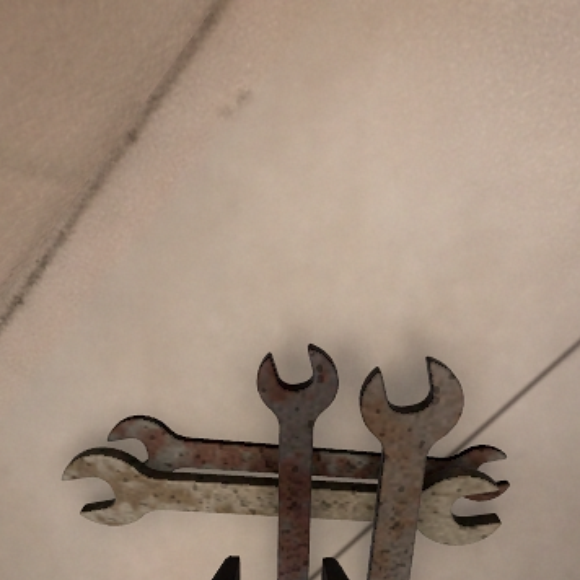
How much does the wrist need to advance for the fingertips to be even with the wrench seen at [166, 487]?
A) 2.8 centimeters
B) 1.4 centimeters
A
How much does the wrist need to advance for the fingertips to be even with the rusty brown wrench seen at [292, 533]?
2.3 centimeters
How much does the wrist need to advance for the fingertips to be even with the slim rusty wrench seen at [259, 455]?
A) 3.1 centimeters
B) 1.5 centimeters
A
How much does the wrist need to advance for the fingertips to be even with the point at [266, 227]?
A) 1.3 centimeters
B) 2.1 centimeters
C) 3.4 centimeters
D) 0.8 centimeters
C
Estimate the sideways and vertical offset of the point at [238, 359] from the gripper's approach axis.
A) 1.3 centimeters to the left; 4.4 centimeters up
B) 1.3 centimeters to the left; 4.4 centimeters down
A
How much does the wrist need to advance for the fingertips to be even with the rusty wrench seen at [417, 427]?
1.7 centimeters
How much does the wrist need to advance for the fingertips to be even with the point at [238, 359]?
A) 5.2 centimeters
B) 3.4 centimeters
B
